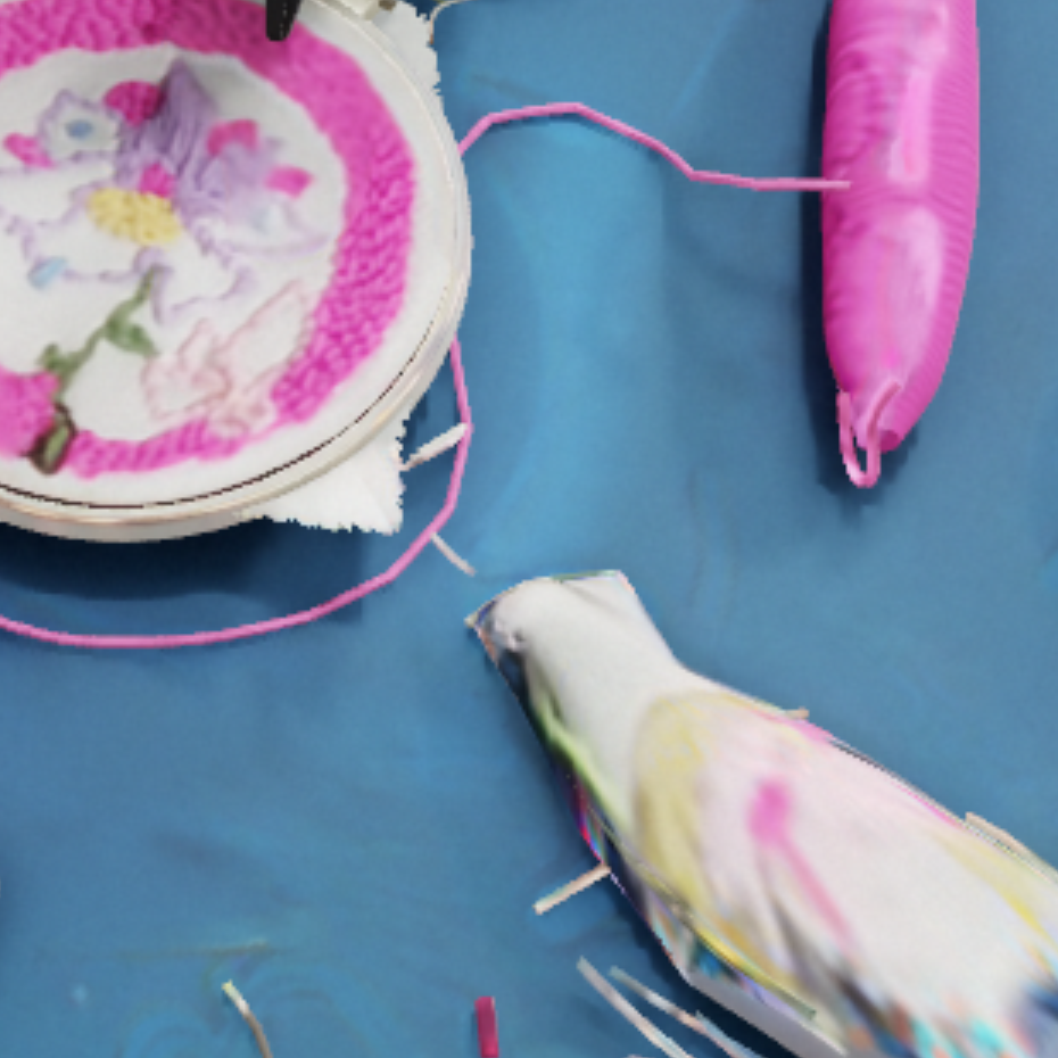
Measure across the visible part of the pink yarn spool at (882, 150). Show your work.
Physical size ≈ 3.7 cm
Opposite edges: (823, 150), (979, 150)
Apparent size = 979 - 823 = 156 px
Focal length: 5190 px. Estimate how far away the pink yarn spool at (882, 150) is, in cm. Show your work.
Distance = focal length · physical size / apparent size = 5190 · 3.7 / 156 = 123.1 cm
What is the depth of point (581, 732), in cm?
120.2
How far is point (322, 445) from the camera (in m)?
1.225
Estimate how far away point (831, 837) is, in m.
1.173
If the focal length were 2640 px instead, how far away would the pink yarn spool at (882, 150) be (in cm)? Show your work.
Distance = focal length · physical size / apparent size = 2640 · 3.7 / 156 = 62.6 cm
